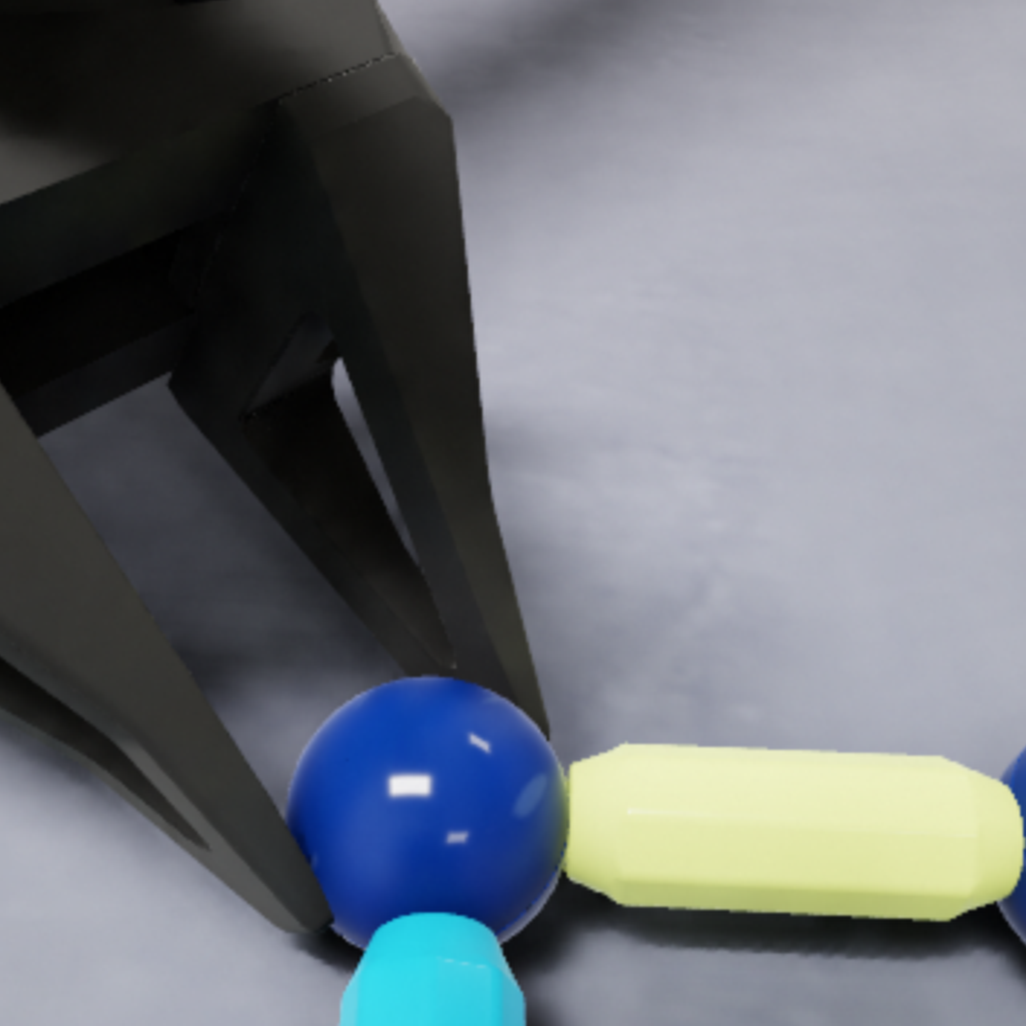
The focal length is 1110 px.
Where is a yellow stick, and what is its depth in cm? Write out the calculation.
Location: (800, 803)
Edges: (569, 820), (1022, 842)
Apparent size = sqrt((1022 - 569)^2 + (842 - 820)^2) = 454 px
Actual size ≈ 5.1 cm
Depth = focal length * actual size / apparent size = 1110 * 5.1 / 454 = 12.5 cm
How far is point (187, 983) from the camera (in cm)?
14.0
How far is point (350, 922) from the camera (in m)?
0.124
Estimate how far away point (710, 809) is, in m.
0.125
